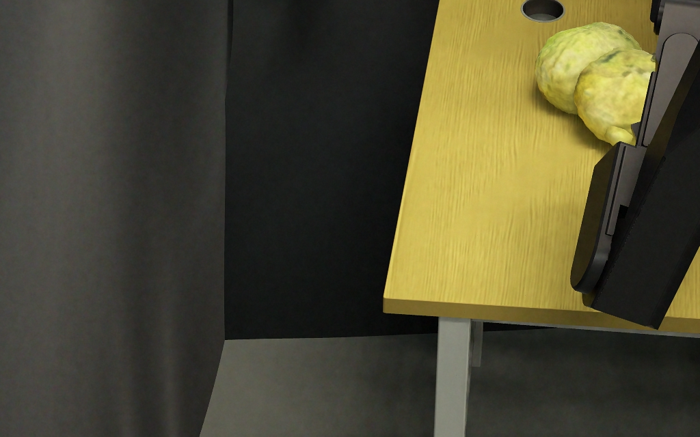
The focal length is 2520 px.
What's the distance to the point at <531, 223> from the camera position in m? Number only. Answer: 3.19
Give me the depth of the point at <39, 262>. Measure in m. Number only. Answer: 2.62
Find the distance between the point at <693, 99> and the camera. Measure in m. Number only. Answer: 2.59
